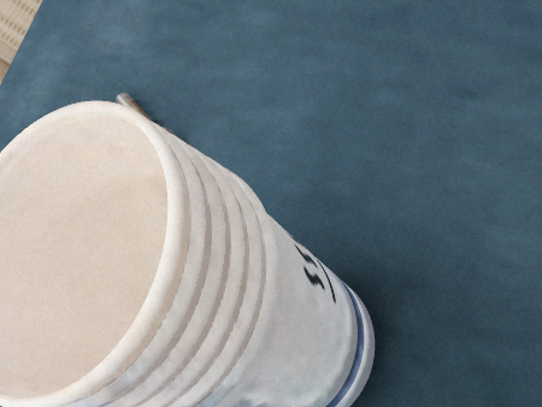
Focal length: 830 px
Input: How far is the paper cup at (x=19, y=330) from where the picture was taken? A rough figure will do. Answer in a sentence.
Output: The distance from the camera to the paper cup at (x=19, y=330) is 22cm.
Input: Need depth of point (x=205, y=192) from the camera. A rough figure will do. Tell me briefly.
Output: The z-distance from the camera to point (x=205, y=192) is 19cm.
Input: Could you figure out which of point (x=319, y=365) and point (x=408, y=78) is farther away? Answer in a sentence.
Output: Ranking point (x=319, y=365) and point (x=408, y=78) by depth, the farther comes out as point (x=408, y=78).
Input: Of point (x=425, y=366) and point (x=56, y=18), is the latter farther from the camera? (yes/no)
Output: Yes
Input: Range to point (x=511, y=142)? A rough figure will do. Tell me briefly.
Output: Point (x=511, y=142) sits 28cm from the camera.
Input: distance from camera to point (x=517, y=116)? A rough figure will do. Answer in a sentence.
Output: The distance between the camera and point (x=517, y=116) comes out to 28cm.
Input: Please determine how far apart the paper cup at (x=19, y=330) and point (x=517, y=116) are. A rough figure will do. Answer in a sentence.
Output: distance from the paper cup at (x=19, y=330) to point (x=517, y=116) is roughly 17cm
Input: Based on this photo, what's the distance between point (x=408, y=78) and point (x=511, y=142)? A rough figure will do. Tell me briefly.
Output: Going straight from point (x=408, y=78) to point (x=511, y=142) covers 5cm.
